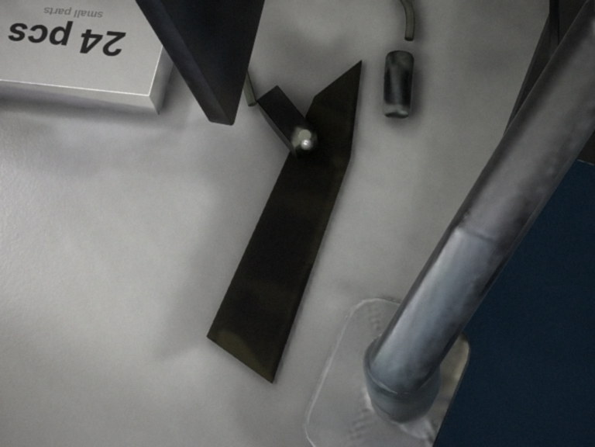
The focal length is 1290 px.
Input: Could you work out the distance between the spot at x=516, y=287 and the spot at x=593, y=257 (millimeters)?
Output: 67 mm
Input: Given 600 mm, is the spot at x=516, y=287 nearer the camera than that? Return a boolean.
Output: false
Input: What depth would a depth sensor at the camera report for the spot at x=593, y=257 (millimeters)?
Output: 1040 mm
Input: Compare the spot at x=523, y=261 with the spot at x=581, y=22: which one is closer to the camera?
Output: the spot at x=581, y=22
Input: What is the direct line distance between the spot at x=523, y=261 and the spot at x=581, y=22 (millimeters)?
Output: 500 mm
Input: Estimate, in the real 3D scene, the distance from the spot at x=396, y=88 to the spot at x=81, y=91. Use millimeters.
Output: 189 mm
Input: What's the range from the camera to the spot at x=81, y=91 (millimeters)?
Output: 779 mm
